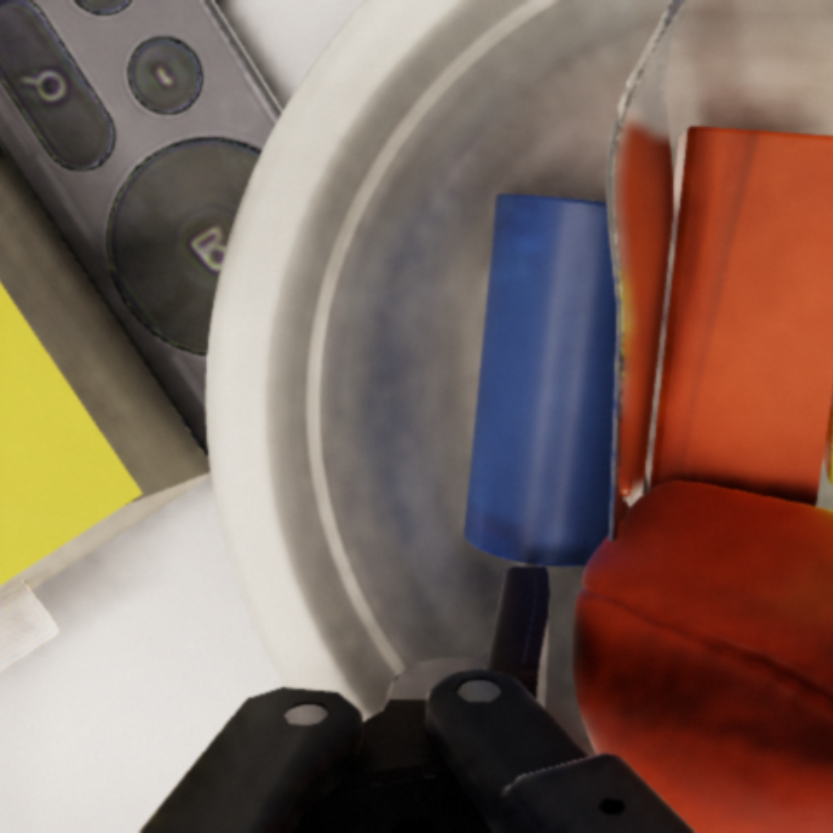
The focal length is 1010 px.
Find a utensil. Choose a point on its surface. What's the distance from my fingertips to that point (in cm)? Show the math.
Where the fingertips would meet: at (742, 612), depth ≈ 16.6 cm
Utensil: at (646, 235), depth ≈ 13.5 cm
Ahead = object depth − fingertip depth = 13.5 − 16.6 = -3.1 cm
Right of the fingertips ≈ -1.9 cm
Down from the fingertips ≈ -5.6 cm
Distance = √(ahead² + right² + down²) = √((-3.1)² + (-1.9)² + (-5.6)²) = 6.7 cm
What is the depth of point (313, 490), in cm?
14.4
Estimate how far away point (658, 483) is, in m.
0.165
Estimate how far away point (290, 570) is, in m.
0.138
